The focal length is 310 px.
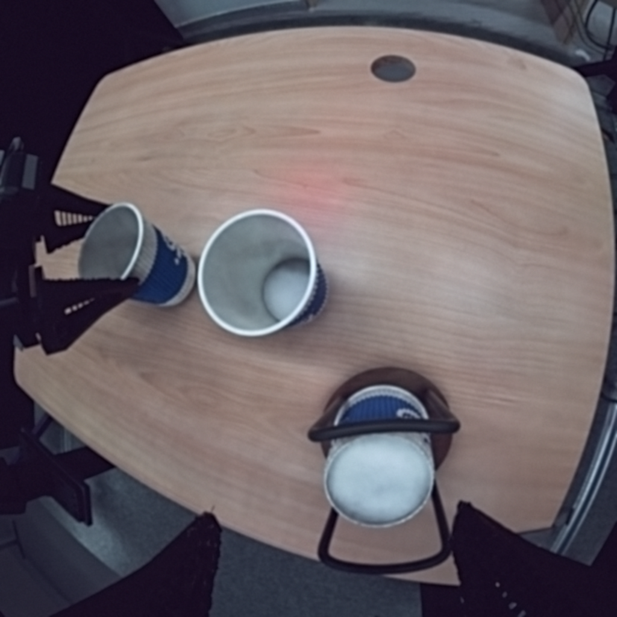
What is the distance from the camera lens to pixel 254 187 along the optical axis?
287 mm

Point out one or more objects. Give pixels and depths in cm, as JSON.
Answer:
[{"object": "brown round cup holder", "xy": [437, 409], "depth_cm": 15.7}, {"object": "paper cup", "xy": [244, 292], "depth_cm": 23.7}]

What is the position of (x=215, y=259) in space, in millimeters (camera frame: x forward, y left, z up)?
(198, 61, 32)

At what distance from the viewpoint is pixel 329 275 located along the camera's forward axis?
262 millimetres

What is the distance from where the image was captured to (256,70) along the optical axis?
306mm

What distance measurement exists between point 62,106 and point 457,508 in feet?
6.245

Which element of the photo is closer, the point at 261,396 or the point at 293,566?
the point at 261,396

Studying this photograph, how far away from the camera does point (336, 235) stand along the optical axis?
0.264 meters

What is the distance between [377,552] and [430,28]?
1552 millimetres

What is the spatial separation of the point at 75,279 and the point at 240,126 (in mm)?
242

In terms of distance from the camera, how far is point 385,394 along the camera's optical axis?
0.685 ft

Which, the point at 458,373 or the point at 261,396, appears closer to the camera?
the point at 458,373

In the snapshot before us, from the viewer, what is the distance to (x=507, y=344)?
22.1cm

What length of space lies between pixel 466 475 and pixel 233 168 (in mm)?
365

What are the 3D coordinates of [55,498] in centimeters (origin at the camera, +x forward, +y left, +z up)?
(32.0, 40.7, -30.5)

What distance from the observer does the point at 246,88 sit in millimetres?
306

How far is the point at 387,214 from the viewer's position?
25.5cm

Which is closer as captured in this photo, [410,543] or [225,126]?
[410,543]
